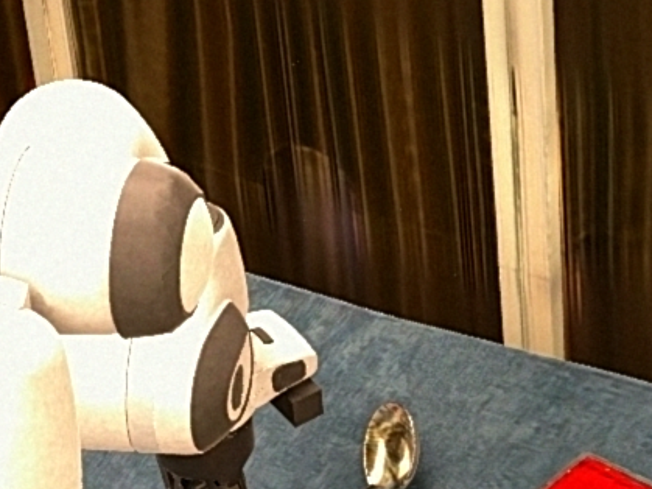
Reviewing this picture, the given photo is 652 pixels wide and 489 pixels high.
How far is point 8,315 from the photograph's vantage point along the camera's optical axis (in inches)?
77.22

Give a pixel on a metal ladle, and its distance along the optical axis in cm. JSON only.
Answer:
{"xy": [385, 469], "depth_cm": 272.5}

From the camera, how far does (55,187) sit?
1989 millimetres

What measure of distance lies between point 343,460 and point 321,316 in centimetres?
17.1

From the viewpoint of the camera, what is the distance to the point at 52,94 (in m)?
2.102

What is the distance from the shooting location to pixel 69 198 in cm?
198.5

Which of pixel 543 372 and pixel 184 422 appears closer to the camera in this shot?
pixel 184 422

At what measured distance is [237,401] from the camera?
240.8 centimetres

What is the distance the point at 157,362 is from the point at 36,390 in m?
0.425

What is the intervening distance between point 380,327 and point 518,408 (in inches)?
6.01

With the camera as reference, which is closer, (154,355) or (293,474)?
(154,355)

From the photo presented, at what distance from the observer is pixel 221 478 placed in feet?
8.352

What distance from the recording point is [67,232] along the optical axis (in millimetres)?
1979

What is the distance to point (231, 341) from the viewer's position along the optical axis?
2395 millimetres

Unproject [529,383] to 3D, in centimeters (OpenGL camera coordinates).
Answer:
(16.4, -11.2, -279.5)

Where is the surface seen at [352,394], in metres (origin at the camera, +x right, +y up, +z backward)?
(0.021, -0.121, -2.802)

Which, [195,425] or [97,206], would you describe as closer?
[97,206]

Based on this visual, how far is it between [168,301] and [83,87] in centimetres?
18.2
